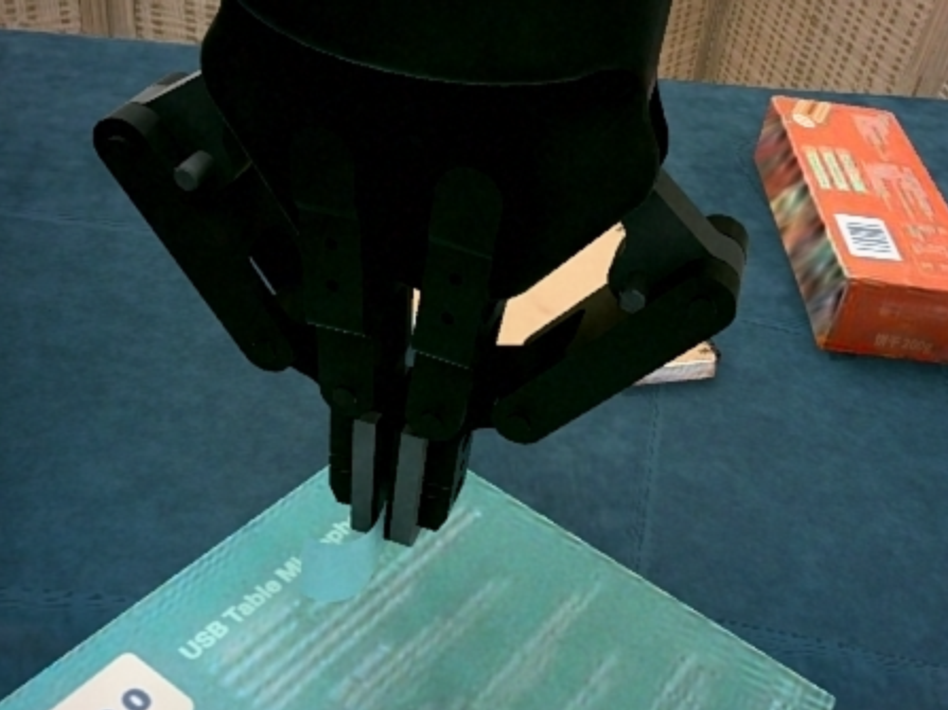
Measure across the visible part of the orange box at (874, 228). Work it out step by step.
Actual size ~ 9.9 cm
Edges: (789, 258), (945, 204)
Size in the image = sqrt((945 - 789)**2 + (258 - 204)**2) = 165 px
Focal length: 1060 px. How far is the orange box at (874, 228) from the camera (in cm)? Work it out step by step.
Distance from the camera = focal length * actual size / size in the image = 1060 * 9.9 / 165 = 63.6 cm
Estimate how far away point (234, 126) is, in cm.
19.2
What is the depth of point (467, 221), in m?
0.18
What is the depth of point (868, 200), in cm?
63.8
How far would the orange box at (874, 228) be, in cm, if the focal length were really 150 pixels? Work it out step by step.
Distance from the camera = focal length * actual size / size in the image = 150 * 9.9 / 165 = 9.0 cm
